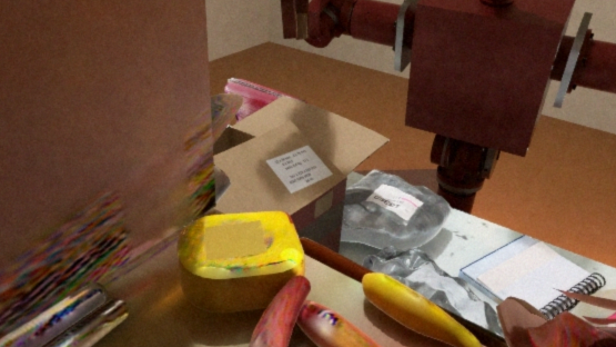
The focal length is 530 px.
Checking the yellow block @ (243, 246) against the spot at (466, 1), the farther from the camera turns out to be the spot at (466, 1).
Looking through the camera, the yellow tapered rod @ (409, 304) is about 30.3 centimeters away.
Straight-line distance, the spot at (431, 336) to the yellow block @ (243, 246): 12.4 centimeters.
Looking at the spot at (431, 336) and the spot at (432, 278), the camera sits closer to the spot at (431, 336).
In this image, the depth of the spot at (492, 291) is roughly 87.2 centimeters.
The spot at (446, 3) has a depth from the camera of 107.6 centimeters.
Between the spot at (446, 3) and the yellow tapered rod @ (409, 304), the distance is 90.7 centimeters.
